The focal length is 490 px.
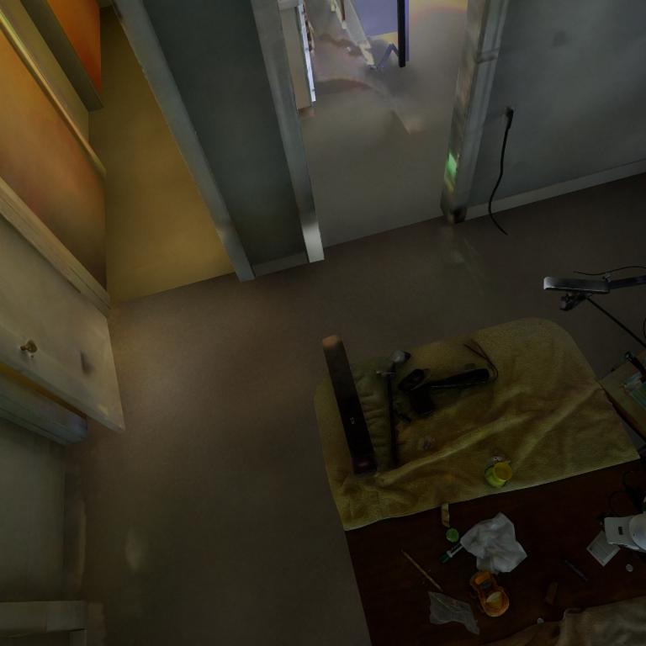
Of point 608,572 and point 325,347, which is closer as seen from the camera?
point 608,572

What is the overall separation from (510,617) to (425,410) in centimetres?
67.0

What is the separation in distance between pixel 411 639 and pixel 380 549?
10.15 inches

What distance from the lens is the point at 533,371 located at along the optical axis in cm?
179.7

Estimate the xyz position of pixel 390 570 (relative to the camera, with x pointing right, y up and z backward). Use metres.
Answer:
(0.216, -0.790, -1.548)

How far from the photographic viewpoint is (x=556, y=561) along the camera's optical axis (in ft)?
4.927

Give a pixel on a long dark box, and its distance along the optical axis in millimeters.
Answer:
(370, 465), 1631 millimeters

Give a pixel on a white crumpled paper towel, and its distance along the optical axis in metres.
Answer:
[501, 541], 1.538 metres

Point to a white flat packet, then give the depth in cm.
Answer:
(600, 552), 149.5 cm

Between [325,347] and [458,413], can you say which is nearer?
[458,413]

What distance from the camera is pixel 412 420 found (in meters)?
1.760

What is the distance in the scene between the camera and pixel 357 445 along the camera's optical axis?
1679 mm

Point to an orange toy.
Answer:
[489, 590]

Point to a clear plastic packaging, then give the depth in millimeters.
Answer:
[442, 605], 1476 millimeters

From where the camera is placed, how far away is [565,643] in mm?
1380

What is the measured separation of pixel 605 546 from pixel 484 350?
73.3cm

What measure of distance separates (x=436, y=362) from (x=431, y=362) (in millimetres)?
16

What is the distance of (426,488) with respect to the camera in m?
1.634

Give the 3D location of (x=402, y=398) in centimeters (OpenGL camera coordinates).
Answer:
(29.7, -28.1, -181.0)

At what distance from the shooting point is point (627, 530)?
125.0cm

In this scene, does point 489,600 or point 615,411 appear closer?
point 489,600

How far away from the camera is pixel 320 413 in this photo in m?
1.826
